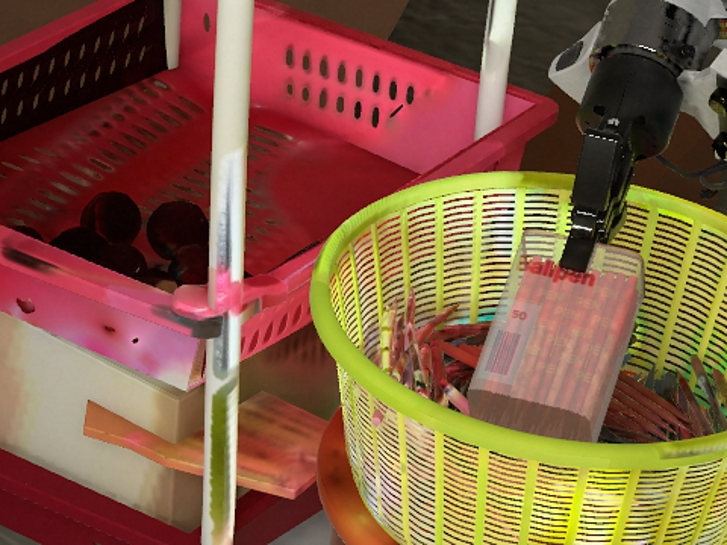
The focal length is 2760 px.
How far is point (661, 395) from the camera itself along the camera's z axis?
227.4 centimetres

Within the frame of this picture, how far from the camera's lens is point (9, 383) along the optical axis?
245.1 centimetres

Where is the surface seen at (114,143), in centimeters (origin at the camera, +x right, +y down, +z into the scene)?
(-24.3, -12.6, 269.9)

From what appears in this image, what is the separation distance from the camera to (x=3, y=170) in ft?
8.50

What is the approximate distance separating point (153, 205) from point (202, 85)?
251 mm

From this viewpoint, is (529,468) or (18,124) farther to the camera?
(18,124)

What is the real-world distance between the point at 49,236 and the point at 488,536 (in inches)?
23.72

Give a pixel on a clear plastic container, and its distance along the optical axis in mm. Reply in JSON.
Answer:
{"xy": [544, 364], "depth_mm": 2051}

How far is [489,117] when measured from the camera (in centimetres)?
260.6

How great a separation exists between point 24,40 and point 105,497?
0.48 meters

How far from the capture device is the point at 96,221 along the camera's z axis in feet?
8.05

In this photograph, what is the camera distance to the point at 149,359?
2306 mm

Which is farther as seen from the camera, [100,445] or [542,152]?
[542,152]

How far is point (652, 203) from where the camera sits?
2.30m

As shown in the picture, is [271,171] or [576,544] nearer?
[576,544]

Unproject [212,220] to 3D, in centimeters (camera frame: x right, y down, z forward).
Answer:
(-11.9, -4.1, 217.9)

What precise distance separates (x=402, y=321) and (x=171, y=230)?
298 millimetres

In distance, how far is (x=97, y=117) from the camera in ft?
8.85

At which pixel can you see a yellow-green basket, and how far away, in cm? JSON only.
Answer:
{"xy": [399, 392], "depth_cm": 200.6}
